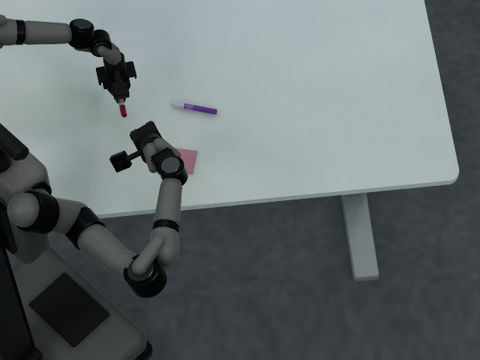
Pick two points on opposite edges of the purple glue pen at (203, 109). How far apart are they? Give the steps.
Physical size ~ 9.5 cm
Endpoints: (183, 105), (217, 112)
Size in the image = sqrt((217 - 183)**2 + (112 - 105)**2) = 35 px
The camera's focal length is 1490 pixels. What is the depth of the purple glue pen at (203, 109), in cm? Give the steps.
Depth = focal length * physical size / size in the image = 1490 * 9.5 / 35 = 404.4 cm
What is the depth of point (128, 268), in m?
3.445
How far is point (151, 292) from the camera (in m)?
3.445
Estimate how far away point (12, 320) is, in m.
4.061
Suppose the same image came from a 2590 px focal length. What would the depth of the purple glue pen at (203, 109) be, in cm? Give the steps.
Depth = focal length * physical size / size in the image = 2590 * 9.5 / 35 = 703.0 cm
